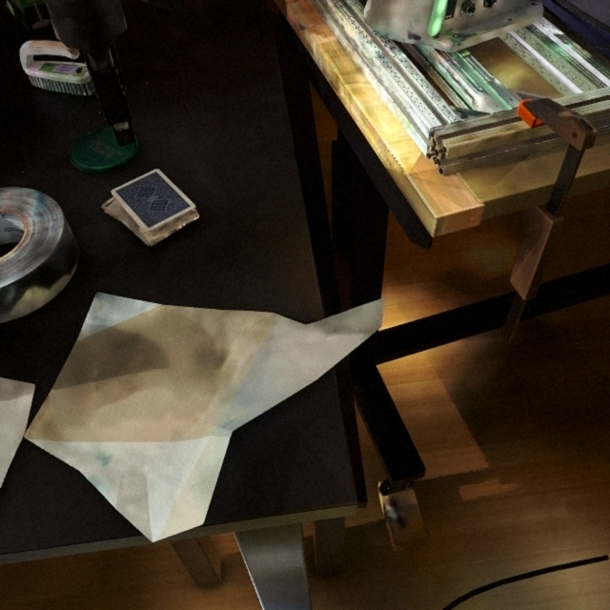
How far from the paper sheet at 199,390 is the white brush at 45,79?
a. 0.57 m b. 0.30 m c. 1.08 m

a

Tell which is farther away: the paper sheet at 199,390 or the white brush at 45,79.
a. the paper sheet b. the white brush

b

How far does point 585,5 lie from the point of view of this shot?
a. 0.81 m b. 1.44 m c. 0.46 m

a

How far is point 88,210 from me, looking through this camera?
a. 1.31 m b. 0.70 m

b

